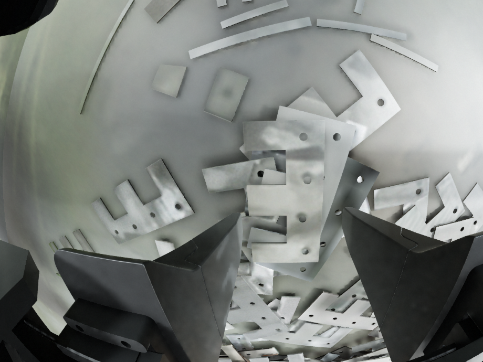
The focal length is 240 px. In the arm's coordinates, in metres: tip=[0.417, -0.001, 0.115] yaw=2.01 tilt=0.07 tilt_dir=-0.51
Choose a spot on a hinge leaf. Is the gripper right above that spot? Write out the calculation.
Hinge leaf: pixel (333, 176)
Spot straight below the gripper: (290, 186)
Gap right in the picture ≈ 0.028 m
Gap up in the picture ≈ 0.006 m
Picture right, in the arm's axes = (cos(yaw), sin(yaw)) = (cos(2.01), sin(2.01)) = (-0.425, 0.905)
Picture up, in the arm's axes = (-sin(yaw), cos(yaw)) = (-0.905, -0.425)
Move = gap right × picture right + gap up × picture up = 0.028 × (-0.425, 0.905) + 0.006 × (-0.905, -0.425) = (-0.017, 0.023) m
Target = tip + move = (0.417, -0.001) + (-0.017, 0.023) = (0.400, 0.022) m
Length of the move = √((-0.017)² + 0.023²) = 0.029 m
Lined up (within 0.02 m)? 0.029 ≥ 0.02, so no
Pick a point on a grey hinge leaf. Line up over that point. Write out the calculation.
Grey hinge leaf: pixel (294, 202)
Spot straight below the gripper: (290, 186)
Gap right in the picture ≈ 0.003 m
Gap up in the picture ≈ -0.010 m
Picture right, in the arm's axes = (cos(yaw), sin(yaw)) = (cos(2.01), sin(2.01)) = (-0.425, 0.905)
Picture up, in the arm's axes = (-sin(yaw), cos(yaw)) = (-0.905, -0.425)
Move = gap right × picture right + gap up × picture up = 0.003 × (-0.425, 0.905) + (-0.010) × (-0.905, -0.425) = (0.008, 0.007) m
Target = tip + move = (0.417, -0.001) + (0.008, 0.007) = (0.425, 0.006) m
Length of the move = √(0.008² + 0.007²) = 0.011 m
Already lined up (within 0.02 m)? 0.011 < 0.02, so yes
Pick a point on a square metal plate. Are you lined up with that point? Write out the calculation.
Square metal plate: pixel (169, 73)
Spot straight below the gripper: (290, 186)
Gap right in the picture ≈ -0.077 m
Gap up in the picture ≈ 0.077 m
Picture right, in the arm's axes = (cos(yaw), sin(yaw)) = (cos(2.01), sin(2.01)) = (-0.425, 0.905)
Picture up, in the arm's axes = (-sin(yaw), cos(yaw)) = (-0.905, -0.425)
Move = gap right × picture right + gap up × picture up = -0.077 × (-0.425, 0.905) + 0.077 × (-0.905, -0.425) = (-0.037, -0.102) m
Target = tip + move = (0.417, -0.001) + (-0.037, -0.102) = (0.380, -0.103) m
Length of the move = √((-0.037)² + (-0.102)²) = 0.109 m
Lined up (within 0.02 m)? 0.109 ≥ 0.02, so no
